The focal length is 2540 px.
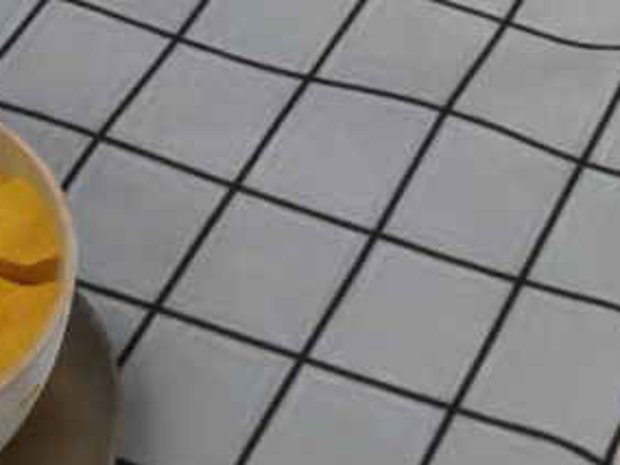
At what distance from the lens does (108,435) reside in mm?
561

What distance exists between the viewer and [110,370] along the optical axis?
574mm

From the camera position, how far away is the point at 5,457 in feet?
1.848

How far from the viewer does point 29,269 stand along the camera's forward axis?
54.4cm

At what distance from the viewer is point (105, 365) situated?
0.576m

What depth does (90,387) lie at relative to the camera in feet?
1.885

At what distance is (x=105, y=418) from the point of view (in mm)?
566
